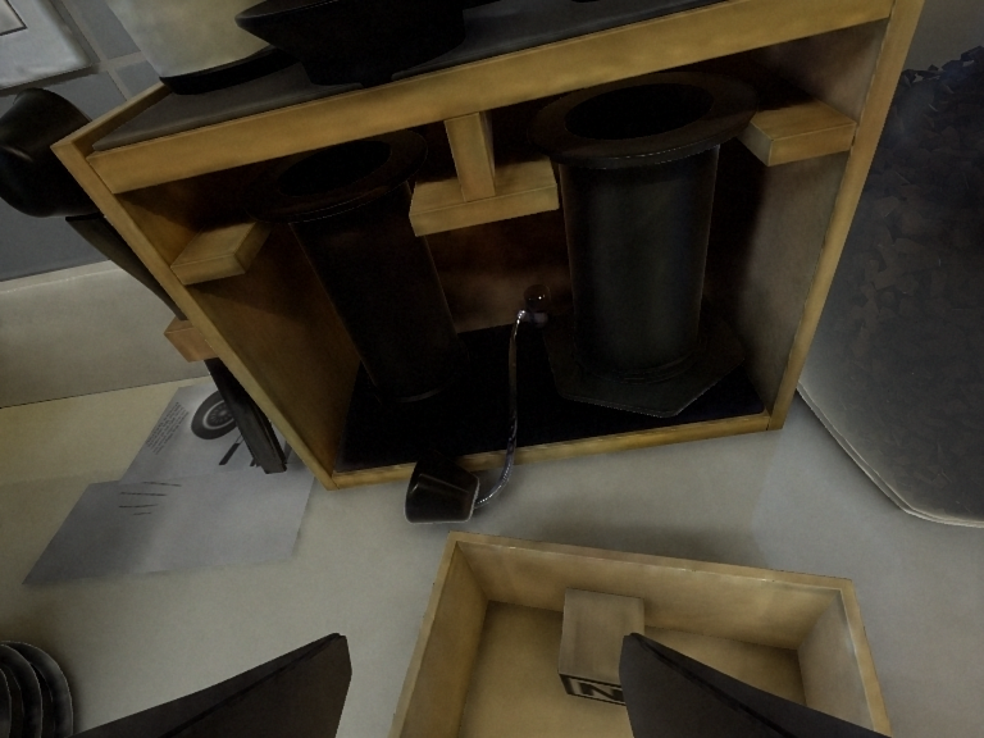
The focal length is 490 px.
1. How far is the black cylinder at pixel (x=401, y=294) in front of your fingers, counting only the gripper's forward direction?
Around 15.6 centimeters forward.
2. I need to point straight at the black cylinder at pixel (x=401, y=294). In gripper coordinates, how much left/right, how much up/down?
It's 4.1 centimeters left and 3.1 centimeters up in the gripper's frame.
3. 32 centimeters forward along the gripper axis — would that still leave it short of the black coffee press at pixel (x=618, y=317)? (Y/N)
N
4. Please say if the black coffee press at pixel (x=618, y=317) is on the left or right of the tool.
That's right.
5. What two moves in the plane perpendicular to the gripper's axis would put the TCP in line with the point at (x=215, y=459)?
The alignment correction needed for the point at (x=215, y=459) in the gripper's frame is 18.0 centimeters left and 9.3 centimeters down.
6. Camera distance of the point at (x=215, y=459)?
32.3 centimeters or so.
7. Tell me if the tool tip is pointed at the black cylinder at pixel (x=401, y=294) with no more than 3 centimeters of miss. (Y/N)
N
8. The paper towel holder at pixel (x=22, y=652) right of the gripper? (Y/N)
N
